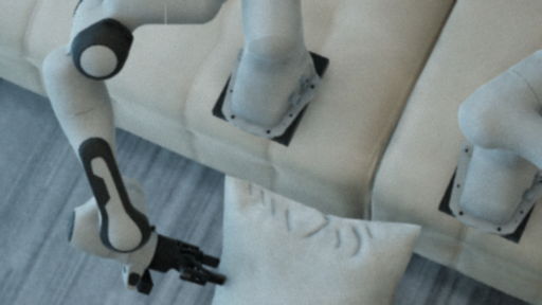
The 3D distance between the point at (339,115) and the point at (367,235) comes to 0.26 m.
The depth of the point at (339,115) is 3.03 m.
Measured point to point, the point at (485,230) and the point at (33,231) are 1.10 m apart.
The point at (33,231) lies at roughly 3.39 m from the camera.
